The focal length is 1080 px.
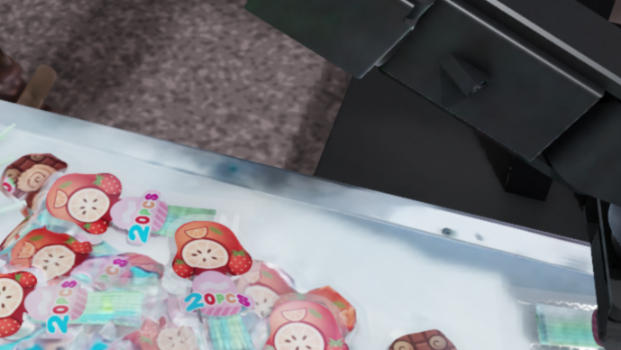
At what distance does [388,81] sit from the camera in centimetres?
147.1

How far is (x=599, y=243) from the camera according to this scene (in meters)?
0.70

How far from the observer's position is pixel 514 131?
598 mm

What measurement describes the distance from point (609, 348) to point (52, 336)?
0.37 meters

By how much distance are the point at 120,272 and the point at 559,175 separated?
12.94 inches

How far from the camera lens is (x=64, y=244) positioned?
79.4cm

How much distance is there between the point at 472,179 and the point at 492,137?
77.2 cm

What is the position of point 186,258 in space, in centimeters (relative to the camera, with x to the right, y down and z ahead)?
(-9.1, 6.1, 78.5)

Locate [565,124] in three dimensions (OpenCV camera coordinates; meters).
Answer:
(0.134, -0.026, 0.585)

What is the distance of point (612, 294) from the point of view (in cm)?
66.8

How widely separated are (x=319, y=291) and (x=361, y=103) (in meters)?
0.69

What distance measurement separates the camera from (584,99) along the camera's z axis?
571 millimetres

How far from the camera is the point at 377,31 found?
0.55 metres

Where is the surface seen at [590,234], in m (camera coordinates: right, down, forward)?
(0.188, 0.040, 0.746)

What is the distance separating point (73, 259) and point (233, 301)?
0.416 ft

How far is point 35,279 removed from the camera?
771 mm

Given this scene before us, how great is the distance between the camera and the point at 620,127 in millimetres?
578
